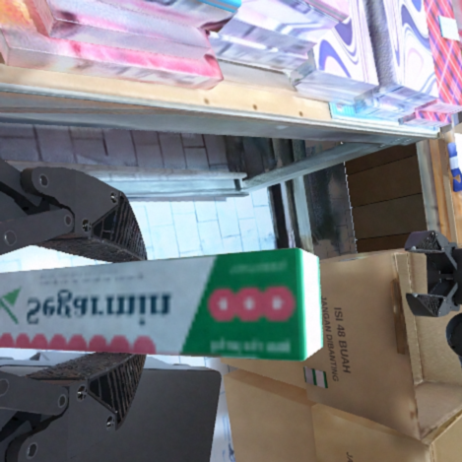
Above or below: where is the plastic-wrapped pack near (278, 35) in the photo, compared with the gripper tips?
above

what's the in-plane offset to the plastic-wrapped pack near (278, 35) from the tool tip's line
69 millimeters to the right, 322 millimeters up

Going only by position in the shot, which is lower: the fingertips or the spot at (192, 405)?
the spot at (192, 405)

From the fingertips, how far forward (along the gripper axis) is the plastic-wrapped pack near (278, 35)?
203 millimeters

